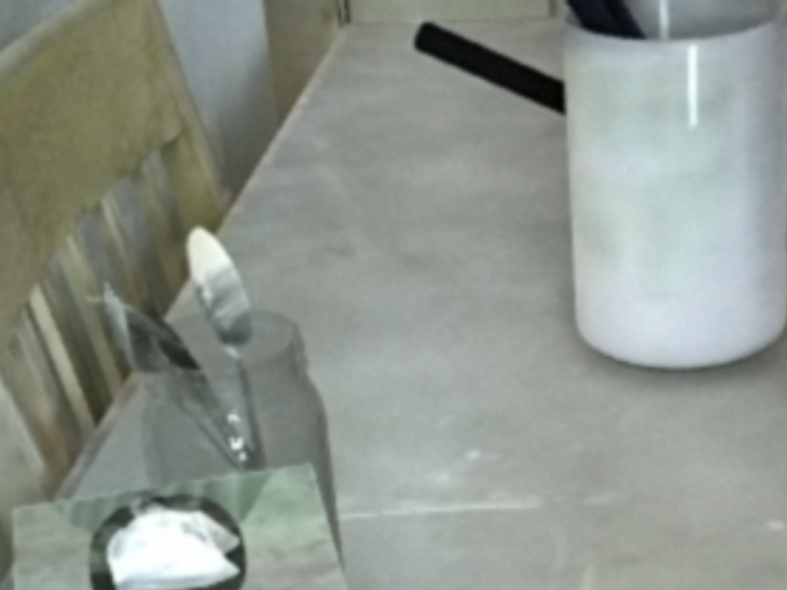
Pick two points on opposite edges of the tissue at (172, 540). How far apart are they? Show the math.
Physical span ≈ 2.9 cm
Edges: (168, 508), (178, 589)
Apparent span = √((178 − 168)² + (589 − 508)²) = 82 px
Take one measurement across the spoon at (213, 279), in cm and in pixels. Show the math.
Physical span ≈ 5.4 cm
Edges: (190, 234), (248, 349)
Apparent span = √((248 − 190)² + (349 − 234)²) = 129 px
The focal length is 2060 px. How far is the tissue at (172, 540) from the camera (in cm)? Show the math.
Distance from the camera = focal length × physical span / apparent span = 2060 × 2.9 / 82 = 72.9 cm
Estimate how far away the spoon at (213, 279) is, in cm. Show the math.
Distance from the camera = focal length × physical span / apparent span = 2060 × 5.4 / 129 = 86.2 cm
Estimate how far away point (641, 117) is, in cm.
104.7
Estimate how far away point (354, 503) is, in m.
1.019
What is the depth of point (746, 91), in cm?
104.4
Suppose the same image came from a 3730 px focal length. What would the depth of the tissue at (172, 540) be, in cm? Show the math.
Distance from the camera = focal length × physical span / apparent span = 3730 × 2.9 / 82 = 131.9 cm
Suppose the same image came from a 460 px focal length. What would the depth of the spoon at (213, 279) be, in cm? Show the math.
Distance from the camera = focal length × physical span / apparent span = 460 × 5.4 / 129 = 19.3 cm
